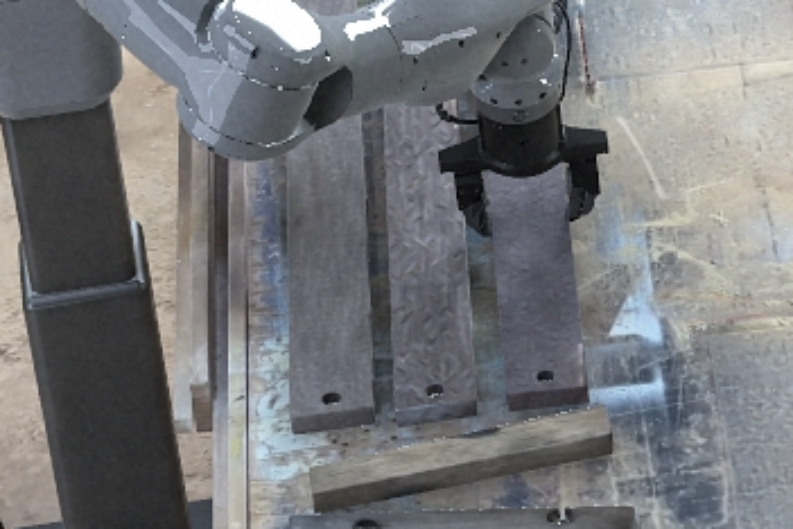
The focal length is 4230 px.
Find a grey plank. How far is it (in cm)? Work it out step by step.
Location: (315, 392)
Endpoints: (287, 275), (370, 273)
Span in the image = √((370 − 287)² + (275 − 273)²) = 83 px
Physical span ≈ 7.5 cm
Depth = focal length × physical span ÷ span in the image = 4230 × 7.5 ÷ 83 = 382.2 cm
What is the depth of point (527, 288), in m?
3.710
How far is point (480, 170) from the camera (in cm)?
372.6
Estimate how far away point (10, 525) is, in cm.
467.5
